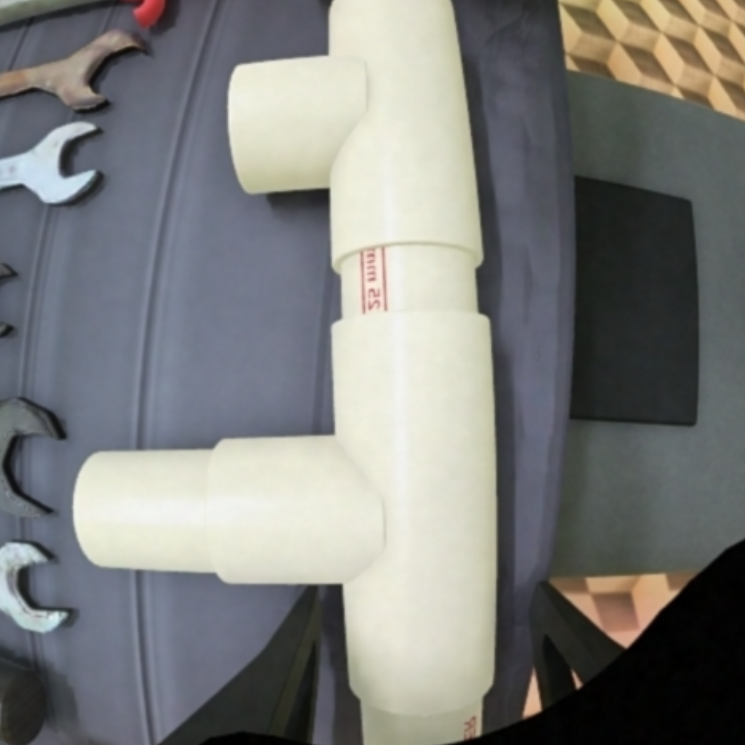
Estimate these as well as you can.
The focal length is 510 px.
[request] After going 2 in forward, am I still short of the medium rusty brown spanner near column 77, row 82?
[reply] yes
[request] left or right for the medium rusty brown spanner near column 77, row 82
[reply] Looks like left.
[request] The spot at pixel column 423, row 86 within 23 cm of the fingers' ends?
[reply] yes
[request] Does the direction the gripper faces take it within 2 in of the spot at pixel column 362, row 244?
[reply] no
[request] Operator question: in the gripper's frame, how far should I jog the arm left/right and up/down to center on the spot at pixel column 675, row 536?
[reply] Shift 0.238 m to the right and 0.163 m down.
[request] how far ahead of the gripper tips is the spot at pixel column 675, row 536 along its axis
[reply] Approximately 0.186 m.
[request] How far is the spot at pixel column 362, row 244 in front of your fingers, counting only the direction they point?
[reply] 0.018 m ahead.
